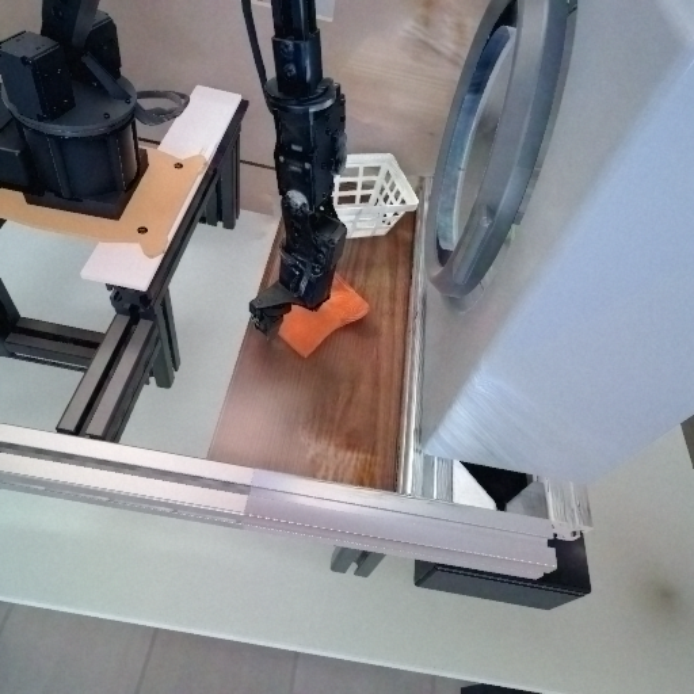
Along the optical axis, the white basket located at x=368, y=224 lies beyond pixel x=678, y=69 by 19.2in.
Along the optical axis, pixel x=171, y=645 lies beyond pixel x=611, y=457 by 27.2in.
Along the optical axis, pixel x=446, y=389 lies beyond the washing machine door located at x=485, y=214 by 3.2in.
In camera coordinates, pixel x=507, y=16 has a depth of 16.7in.
Pixel x=548, y=411 sits 14.7in from the camera.
The image puts pixel x=50, y=30 at a depth of 15.0in.
The distance from the white basket located at x=368, y=224 to the washing machine door located at x=485, y=214 is 14.3in.
